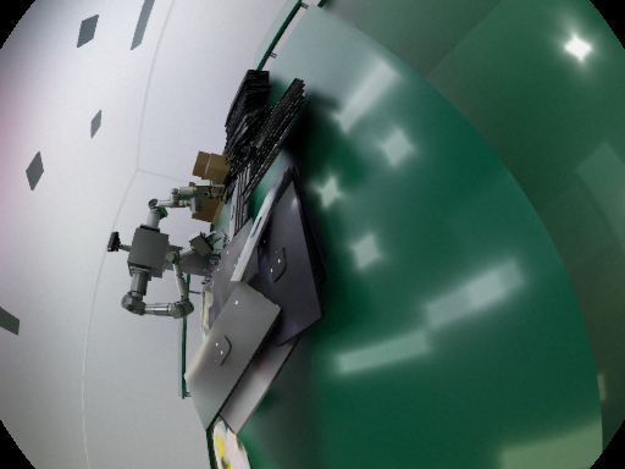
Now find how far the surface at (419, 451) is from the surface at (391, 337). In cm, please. 19.3
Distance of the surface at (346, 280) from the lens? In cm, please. 48.3
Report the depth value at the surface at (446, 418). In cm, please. 23.4
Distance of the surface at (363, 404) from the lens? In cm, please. 36.0
